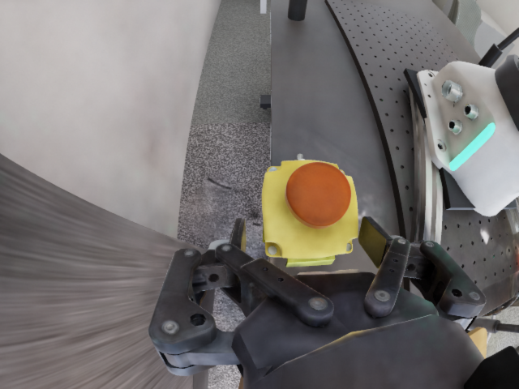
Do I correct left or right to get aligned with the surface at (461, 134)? Right!
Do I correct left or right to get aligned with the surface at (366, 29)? Right!
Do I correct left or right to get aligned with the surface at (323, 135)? Right!
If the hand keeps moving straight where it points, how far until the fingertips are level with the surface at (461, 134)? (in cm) Close to 3.2 centimetres.
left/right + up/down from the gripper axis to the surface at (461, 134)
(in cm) You'd move 18.6 centimetres to the right and 8.1 centimetres up.
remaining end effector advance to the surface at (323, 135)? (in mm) About 112 millimetres, forward only.
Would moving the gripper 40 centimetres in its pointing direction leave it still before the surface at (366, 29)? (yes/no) no
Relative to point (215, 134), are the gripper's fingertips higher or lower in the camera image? In the camera image, the gripper's fingertips appear lower than point (215, 134).
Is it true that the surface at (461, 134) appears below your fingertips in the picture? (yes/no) No.
